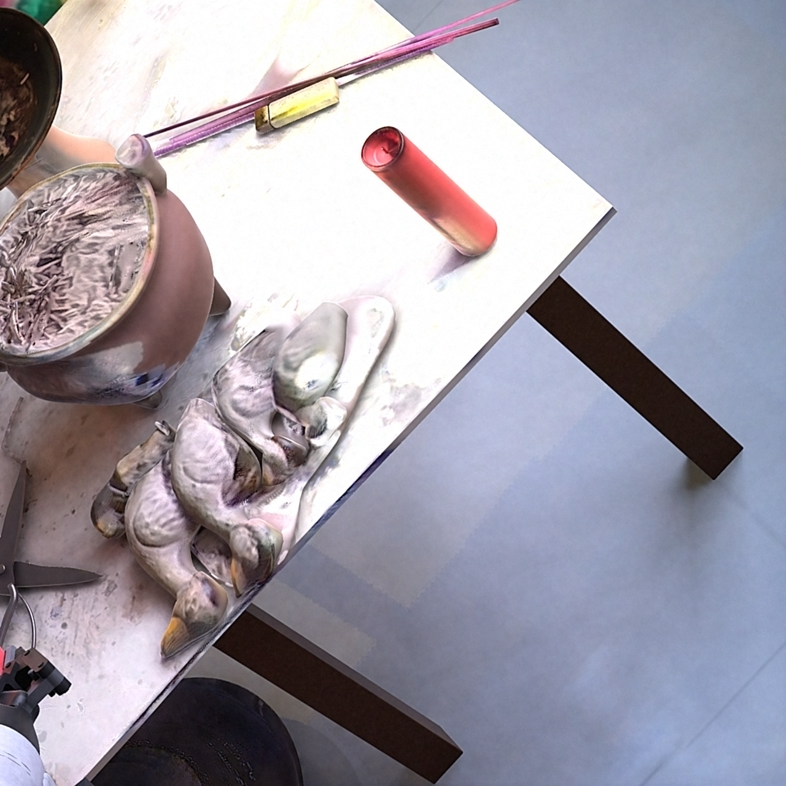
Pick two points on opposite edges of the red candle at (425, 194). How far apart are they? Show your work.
True size ≈ 3.6 cm
Edge pixels: (412, 209), (445, 173)
Size in the image = √((445 − 412)² + (209 − 173)²) = 49 px
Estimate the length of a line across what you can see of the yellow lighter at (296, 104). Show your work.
True size ≈ 7.7 cm
Edge pixels: (254, 123), (338, 87)
Size in the image = √((338 − 254)² + (123 − 87)²) = 91 px
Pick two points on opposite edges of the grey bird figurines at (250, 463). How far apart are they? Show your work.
True size ≈ 26.0 cm
Edge pixels: (141, 566), (391, 331)
Size in the image = √((391 − 141)² + (566 − 331)²) = 343 px
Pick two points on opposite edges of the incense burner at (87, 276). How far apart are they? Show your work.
True size ≈ 19.9 cm
Edge pixels: (39, 183), (156, 408)
Size in the image = √((156 − 39)² + (408 − 183)²) = 254 px
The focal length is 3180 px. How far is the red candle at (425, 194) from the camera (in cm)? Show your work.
Distance = focal length × true size / size in the image = 3180 × 3.6 / 49 = 233.6 cm
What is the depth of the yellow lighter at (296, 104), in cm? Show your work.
Distance = focal length × true size / size in the image = 3180 × 7.7 / 91 = 269.1 cm
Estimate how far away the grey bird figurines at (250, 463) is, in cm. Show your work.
Distance = focal length × true size / size in the image = 3180 × 26.0 / 343 = 241.0 cm
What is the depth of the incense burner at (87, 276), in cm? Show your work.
Distance = focal length × true size / size in the image = 3180 × 19.9 / 254 = 249.1 cm
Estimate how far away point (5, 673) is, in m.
2.202
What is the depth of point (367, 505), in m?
3.005
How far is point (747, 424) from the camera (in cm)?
283.0
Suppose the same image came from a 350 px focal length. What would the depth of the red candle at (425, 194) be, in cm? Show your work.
Distance = focal length × true size / size in the image = 350 × 3.6 / 49 = 25.7 cm
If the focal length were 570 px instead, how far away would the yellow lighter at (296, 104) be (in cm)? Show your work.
Distance = focal length × true size / size in the image = 570 × 7.7 / 91 = 48.2 cm
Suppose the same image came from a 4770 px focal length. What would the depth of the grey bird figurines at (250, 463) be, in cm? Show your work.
Distance = focal length × true size / size in the image = 4770 × 26.0 / 343 = 361.6 cm
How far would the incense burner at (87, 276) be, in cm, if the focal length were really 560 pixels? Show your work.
Distance = focal length × true size / size in the image = 560 × 19.9 / 254 = 43.9 cm
